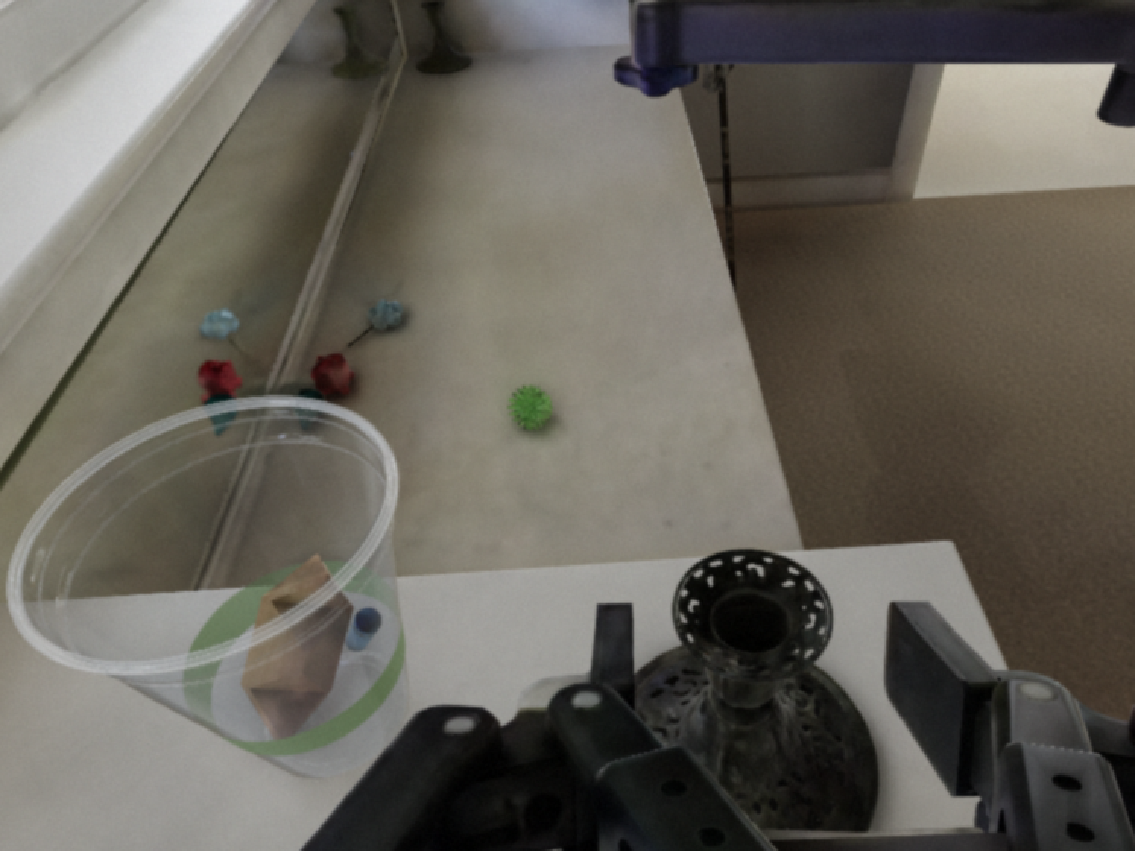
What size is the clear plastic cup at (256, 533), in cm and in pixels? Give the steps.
Actual size ≈ 9.5 cm
Edges: (173, 710), (320, 401)
Size in the image = √((320 - 173)² + (710 - 401)²) = 342 px
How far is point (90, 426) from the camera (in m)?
0.480
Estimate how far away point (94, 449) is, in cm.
48.3
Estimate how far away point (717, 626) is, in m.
0.227
